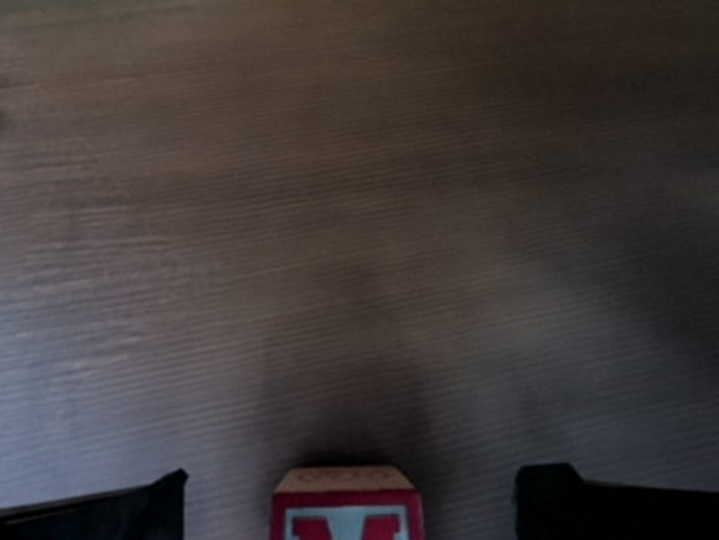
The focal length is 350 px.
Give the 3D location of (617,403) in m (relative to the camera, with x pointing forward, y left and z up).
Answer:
(0.113, -0.075, -0.038)

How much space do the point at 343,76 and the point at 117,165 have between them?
0.103 m

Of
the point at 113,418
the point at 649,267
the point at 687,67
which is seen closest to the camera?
the point at 113,418

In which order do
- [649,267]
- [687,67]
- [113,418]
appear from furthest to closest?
[687,67] > [649,267] > [113,418]

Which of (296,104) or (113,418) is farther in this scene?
(296,104)

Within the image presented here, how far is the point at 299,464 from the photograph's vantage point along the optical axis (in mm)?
101

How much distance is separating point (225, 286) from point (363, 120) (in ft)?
0.291

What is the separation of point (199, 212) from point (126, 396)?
0.210 feet

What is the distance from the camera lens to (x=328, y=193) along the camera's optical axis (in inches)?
5.19

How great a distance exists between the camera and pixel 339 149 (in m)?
0.139

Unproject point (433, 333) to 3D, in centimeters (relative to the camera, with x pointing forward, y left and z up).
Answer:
(11.6, -2.3, -1.9)

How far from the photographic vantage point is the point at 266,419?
0.340 feet

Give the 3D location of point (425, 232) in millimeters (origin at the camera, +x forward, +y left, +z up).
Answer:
(129, -23, 14)

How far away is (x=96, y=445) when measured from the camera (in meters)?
0.098

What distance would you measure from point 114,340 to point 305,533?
8.2 centimetres

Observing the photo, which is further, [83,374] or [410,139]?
[410,139]

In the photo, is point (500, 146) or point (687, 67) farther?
point (687, 67)

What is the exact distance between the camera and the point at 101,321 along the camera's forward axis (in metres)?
0.110

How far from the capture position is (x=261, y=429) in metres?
0.103

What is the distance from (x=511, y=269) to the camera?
126 millimetres

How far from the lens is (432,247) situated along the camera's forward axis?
127 millimetres

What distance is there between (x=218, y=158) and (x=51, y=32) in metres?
0.122

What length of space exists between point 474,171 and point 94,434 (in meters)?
0.154
